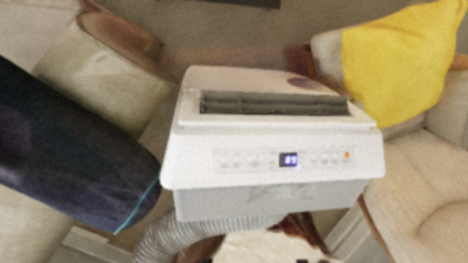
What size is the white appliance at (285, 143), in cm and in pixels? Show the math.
Real size ≈ 45.7 cm
Edges: (167, 143), (383, 143)
Size in pixels = 383 − 167 = 216 px
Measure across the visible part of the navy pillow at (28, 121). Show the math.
Real size ≈ 17.1 cm
Edges: (1, 184), (45, 84)
Size in pixels = √((45 − 1)² + (184 − 84)²) = 109 px
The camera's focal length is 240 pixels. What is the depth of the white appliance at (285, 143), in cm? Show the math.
Distance = focal length × real size / size in pixels = 240 × 45.7 / 216 = 50.8 cm
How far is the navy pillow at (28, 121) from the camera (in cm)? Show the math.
Distance = focal length × real size / size in pixels = 240 × 17.1 / 109 = 37.7 cm
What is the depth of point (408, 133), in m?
1.050
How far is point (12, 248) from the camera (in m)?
0.525
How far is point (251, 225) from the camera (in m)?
0.707
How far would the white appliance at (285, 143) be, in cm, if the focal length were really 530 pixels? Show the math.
Distance = focal length × real size / size in pixels = 530 × 45.7 / 216 = 112.1 cm
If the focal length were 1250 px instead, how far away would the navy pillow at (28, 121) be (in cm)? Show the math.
Distance = focal length × real size / size in pixels = 1250 × 17.1 / 109 = 196.1 cm
